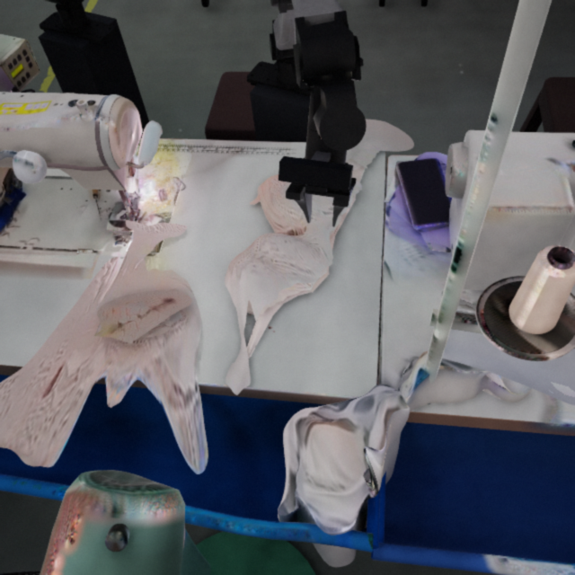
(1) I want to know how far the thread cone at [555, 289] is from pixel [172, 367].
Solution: about 53.2 centimeters
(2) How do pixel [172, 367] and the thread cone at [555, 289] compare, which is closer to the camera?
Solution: the thread cone at [555, 289]
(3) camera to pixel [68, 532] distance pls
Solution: about 50.1 centimeters
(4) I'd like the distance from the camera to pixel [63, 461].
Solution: about 108.5 centimeters
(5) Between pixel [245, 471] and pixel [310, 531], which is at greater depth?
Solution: pixel [245, 471]
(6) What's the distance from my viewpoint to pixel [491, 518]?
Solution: about 97.5 centimeters
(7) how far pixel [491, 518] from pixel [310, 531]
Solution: about 39.4 centimeters
